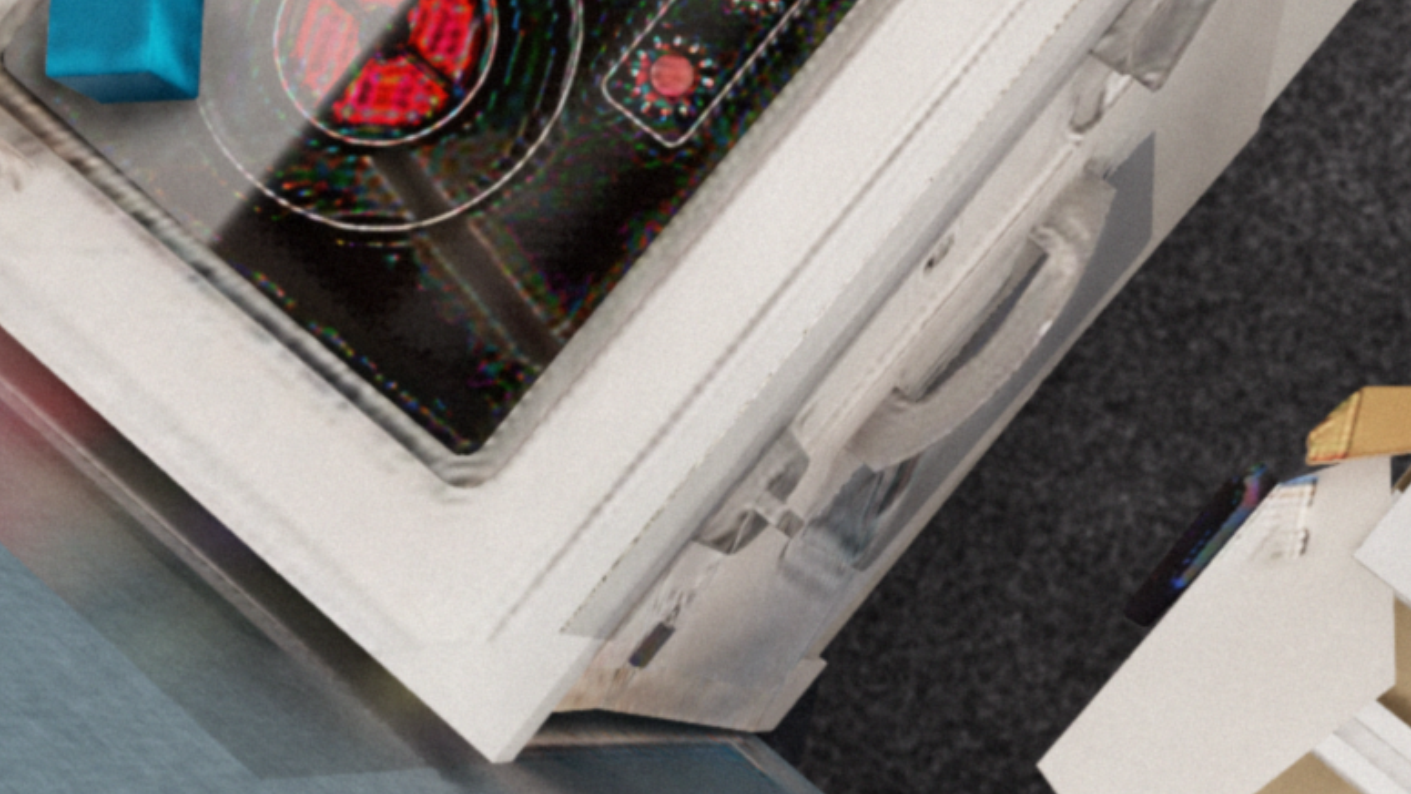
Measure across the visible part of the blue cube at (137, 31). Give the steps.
True size ≈ 4.1 cm
Opposite edges: (47, 31), (202, 31)
Size in pixels = 202 − 47 = 155 px
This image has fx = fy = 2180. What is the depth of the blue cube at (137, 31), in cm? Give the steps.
Distance = focal length × true size / size in pixels = 2180 × 4.1 / 155 = 57.7 cm
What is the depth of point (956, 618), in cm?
108.9
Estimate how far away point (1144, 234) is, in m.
0.94
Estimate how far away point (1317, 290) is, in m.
1.09
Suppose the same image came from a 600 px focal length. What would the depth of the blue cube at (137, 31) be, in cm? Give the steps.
Distance = focal length × true size / size in pixels = 600 × 4.1 / 155 = 15.9 cm
